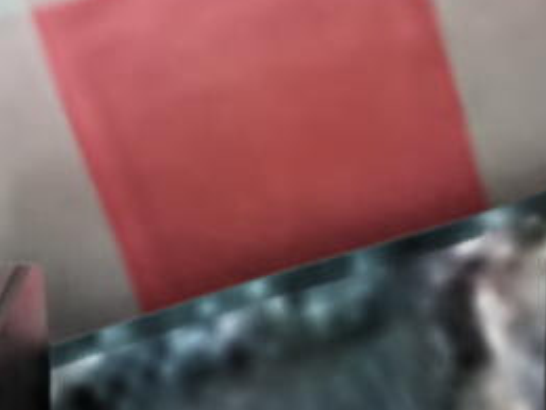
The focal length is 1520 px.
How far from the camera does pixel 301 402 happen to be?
0.158 meters

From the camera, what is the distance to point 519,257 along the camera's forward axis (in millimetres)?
158

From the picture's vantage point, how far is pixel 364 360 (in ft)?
0.517

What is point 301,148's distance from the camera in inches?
6.51

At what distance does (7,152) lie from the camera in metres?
0.166

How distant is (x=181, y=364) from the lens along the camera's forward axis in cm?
15.9

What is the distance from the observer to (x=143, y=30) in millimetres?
161

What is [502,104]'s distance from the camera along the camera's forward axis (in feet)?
0.535

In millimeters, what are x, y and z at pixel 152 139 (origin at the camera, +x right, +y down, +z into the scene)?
(-13, -7, 165)

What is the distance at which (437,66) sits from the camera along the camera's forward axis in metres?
0.162
